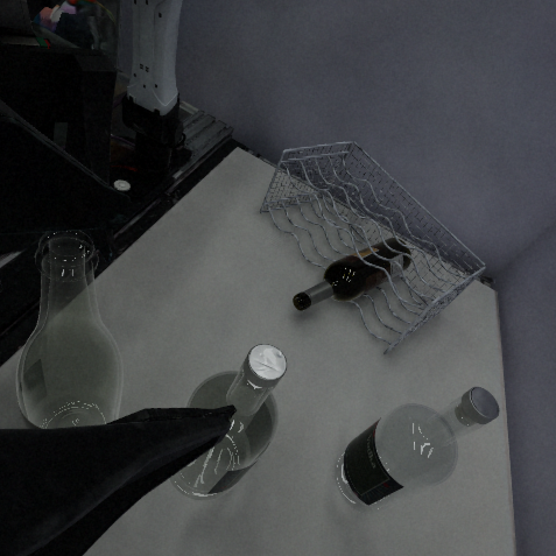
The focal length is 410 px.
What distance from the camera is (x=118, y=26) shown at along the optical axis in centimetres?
96.3

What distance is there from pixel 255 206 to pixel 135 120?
26.4cm

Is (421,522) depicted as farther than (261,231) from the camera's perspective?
No

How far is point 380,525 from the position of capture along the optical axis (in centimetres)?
49.8

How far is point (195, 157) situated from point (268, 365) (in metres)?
0.666

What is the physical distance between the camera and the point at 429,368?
2.311 ft

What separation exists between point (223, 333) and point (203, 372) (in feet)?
0.234

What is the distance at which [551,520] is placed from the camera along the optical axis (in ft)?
1.691

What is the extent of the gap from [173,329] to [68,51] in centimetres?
40.1

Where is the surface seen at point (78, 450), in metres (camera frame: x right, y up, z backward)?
(-0.029, -0.026, -0.062)

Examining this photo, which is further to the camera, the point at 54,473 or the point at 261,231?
the point at 261,231

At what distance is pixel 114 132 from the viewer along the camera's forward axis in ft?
2.736

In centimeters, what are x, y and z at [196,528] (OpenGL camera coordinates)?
(-8.7, -27.1, -43.6)

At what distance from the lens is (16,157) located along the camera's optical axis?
0.121 metres

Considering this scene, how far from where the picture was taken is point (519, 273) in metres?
0.902

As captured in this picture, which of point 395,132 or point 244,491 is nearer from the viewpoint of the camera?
point 244,491

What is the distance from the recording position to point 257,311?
0.659 m
